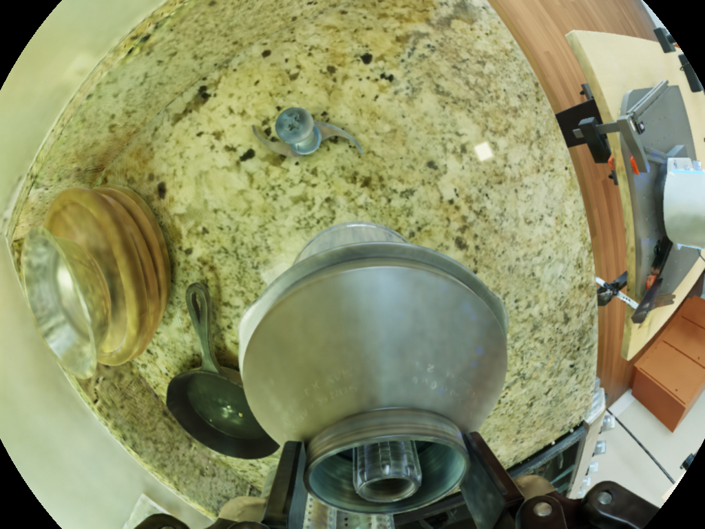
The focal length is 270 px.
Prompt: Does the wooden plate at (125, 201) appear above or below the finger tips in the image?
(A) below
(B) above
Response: (B)

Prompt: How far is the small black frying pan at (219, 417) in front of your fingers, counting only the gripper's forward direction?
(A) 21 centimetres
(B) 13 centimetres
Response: (A)

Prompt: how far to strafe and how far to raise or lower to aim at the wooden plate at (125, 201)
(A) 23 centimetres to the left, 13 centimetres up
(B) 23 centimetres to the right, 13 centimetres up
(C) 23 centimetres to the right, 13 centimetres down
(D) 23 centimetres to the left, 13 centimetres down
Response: (A)

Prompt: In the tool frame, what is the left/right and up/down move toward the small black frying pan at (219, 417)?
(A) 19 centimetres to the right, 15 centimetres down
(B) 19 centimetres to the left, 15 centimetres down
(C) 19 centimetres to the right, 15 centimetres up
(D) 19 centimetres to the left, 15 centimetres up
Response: (B)

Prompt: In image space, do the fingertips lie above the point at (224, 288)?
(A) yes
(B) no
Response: (B)

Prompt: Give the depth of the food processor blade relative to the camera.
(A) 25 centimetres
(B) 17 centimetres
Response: (B)

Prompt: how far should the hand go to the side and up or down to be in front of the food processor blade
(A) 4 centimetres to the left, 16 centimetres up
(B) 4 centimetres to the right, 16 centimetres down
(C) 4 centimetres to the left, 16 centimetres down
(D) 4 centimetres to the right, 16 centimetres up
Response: (A)

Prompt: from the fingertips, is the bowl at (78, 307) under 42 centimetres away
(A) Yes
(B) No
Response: (A)

